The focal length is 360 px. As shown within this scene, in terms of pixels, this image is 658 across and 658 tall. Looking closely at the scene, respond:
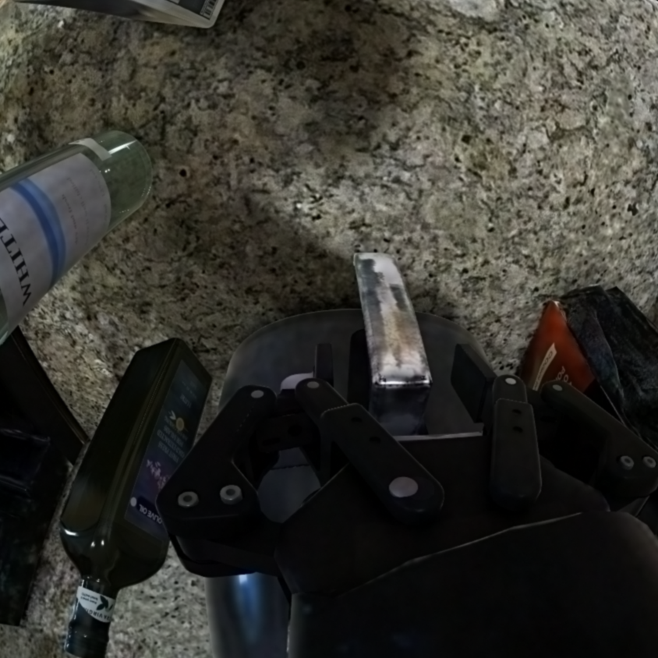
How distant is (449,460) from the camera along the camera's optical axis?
0.085m

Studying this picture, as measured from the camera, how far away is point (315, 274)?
306 mm

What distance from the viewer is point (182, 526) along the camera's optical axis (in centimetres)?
6.5

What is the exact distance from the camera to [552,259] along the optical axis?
29.2 cm

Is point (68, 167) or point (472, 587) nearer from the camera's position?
point (472, 587)

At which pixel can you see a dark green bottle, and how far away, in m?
(139,436), 0.250 m

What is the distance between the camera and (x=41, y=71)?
0.174 m

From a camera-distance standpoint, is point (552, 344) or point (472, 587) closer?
point (472, 587)

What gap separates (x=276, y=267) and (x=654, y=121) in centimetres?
38.7

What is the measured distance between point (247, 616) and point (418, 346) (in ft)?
0.529

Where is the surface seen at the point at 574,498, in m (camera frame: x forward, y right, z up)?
(0.067, 0.061, -0.041)

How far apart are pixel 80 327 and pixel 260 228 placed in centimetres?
24.6

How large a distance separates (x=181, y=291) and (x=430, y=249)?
22.7 cm

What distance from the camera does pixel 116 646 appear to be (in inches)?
9.84

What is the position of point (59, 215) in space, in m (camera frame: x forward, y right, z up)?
(0.142, -0.137, 0.059)

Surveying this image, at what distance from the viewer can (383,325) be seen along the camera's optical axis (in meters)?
0.183

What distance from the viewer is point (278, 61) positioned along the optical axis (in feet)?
0.653

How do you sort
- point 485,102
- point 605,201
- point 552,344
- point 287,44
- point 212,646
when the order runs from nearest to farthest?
point 212,646 < point 287,44 < point 485,102 < point 605,201 < point 552,344
